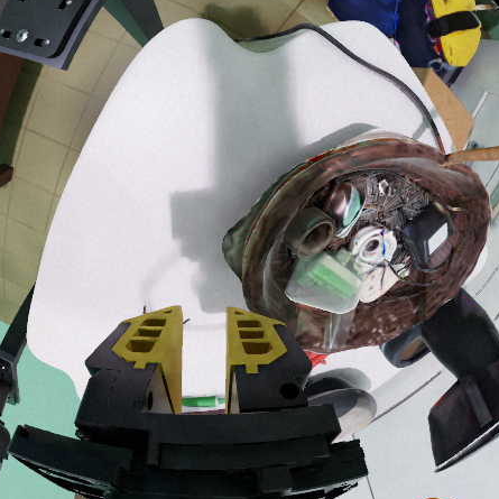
fingers to the brown tape roll near (325, 231) how far
Answer in centimetres. Answer in JSON. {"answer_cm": 13.6}
How far to the side of the end effector does the white ring near (360, 240) lie? Answer in centimetres. Answer in JSON. Use signs: + is right. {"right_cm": 14.6}
Needed: the hand-frame displacement taking the fingertips to the black power adapter near (426, 240). Answer in centimetres. Answer in JSON. Positive means right and down and forward. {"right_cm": 22.8, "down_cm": -1.1, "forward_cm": 8.8}
Lateral offset, tool tip to the long black cord near (324, 33)? Answer in centimetres. Answer in JSON. Count right as positive. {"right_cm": 9.1}
need to line the fingers up with the translucent green packet near (314, 275), which way, left or right? Answer in JSON. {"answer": "right"}
What planar move lines the claw up with the surface at (246, 185), no forward motion? Answer in centimetres. Answer in JSON. Positive means right and down. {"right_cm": 3.2, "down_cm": -4.6}
Is the gap between the fingertips and the surface at (389, 194) smaller than 30 cm? Answer in JSON. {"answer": true}
Camera view: the surface at (352, 160) left or right of the gripper? Answer in JSON. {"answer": "right"}
